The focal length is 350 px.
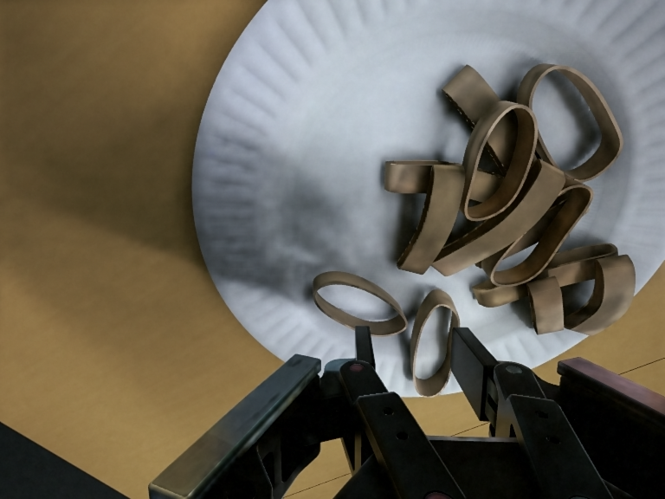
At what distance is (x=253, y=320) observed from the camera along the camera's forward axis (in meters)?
0.183

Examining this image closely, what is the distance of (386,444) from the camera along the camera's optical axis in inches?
2.99

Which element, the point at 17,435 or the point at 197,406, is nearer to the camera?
the point at 197,406

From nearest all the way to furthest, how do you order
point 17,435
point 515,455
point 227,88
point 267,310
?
point 515,455 < point 227,88 < point 267,310 < point 17,435

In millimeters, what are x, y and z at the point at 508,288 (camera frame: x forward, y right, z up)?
(181, 92, -21)

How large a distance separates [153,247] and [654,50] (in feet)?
0.763

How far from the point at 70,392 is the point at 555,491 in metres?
0.280

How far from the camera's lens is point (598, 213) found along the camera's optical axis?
0.556 feet

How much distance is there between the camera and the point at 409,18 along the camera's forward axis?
12.6 centimetres

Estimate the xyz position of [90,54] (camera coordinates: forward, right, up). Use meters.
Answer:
(0.140, -0.098, 0.079)

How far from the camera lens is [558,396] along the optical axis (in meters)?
0.110

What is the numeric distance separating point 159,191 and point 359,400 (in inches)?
5.35

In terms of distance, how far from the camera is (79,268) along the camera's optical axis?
0.613ft

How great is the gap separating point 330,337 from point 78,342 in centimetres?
15.6

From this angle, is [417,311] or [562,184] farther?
[417,311]

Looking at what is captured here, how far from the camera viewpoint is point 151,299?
0.646 feet

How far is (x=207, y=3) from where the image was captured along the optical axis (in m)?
0.132
